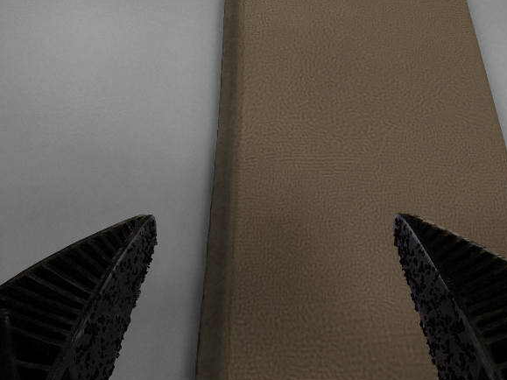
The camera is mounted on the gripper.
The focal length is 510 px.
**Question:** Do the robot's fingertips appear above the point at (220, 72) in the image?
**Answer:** no

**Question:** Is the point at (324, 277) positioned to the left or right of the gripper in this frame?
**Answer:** right

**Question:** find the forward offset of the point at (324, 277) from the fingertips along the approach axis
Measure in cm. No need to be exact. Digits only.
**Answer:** 4

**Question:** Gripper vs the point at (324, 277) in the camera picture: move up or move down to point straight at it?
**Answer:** down

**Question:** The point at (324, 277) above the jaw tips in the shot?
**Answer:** no

